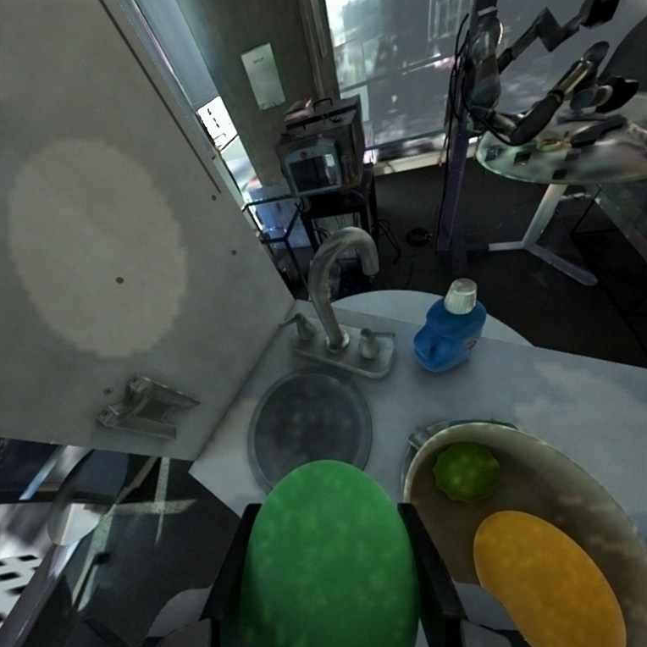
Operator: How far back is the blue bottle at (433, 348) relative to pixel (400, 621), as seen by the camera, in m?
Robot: 0.187 m
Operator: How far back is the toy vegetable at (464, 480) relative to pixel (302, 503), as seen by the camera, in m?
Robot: 0.096 m
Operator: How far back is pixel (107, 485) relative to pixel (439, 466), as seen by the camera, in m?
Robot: 1.011 m
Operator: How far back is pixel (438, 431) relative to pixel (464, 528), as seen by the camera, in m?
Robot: 0.056 m
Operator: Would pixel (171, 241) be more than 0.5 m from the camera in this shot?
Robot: No
